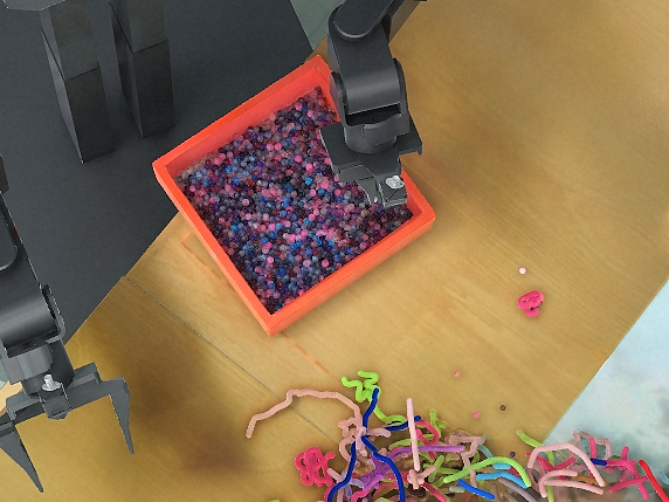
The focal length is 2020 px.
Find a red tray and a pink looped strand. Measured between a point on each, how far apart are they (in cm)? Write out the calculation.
Red tray: at (294, 90), depth ≈ 239.7 cm
Pink looped strand: at (314, 467), depth ≈ 230.6 cm
Difference in the image plane ≈ 43.7 cm
Depth difference = 239.7 − 230.6 = 9.1 cm
Straight-line distance = √(difference in the image plane² + depth difference²) = √(43.7² + 9.1²) = 44.6 cm
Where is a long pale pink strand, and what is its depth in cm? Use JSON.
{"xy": [358, 423], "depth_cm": 231.4}
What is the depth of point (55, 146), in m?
2.917
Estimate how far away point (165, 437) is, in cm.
232.5
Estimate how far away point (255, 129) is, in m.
2.404
